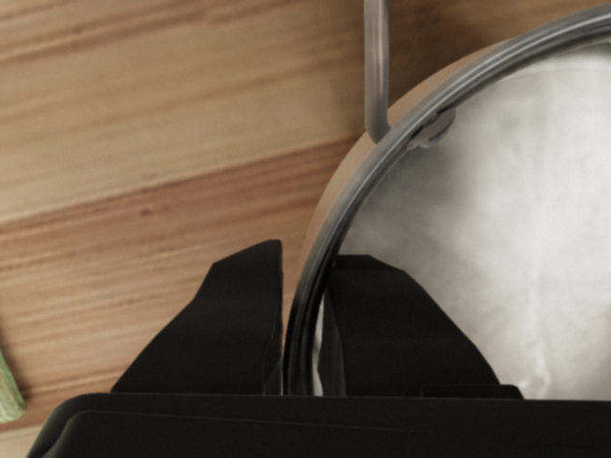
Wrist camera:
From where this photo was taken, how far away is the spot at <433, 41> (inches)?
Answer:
approx. 4.9 inches
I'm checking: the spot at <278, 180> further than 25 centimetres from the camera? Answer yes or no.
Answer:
no
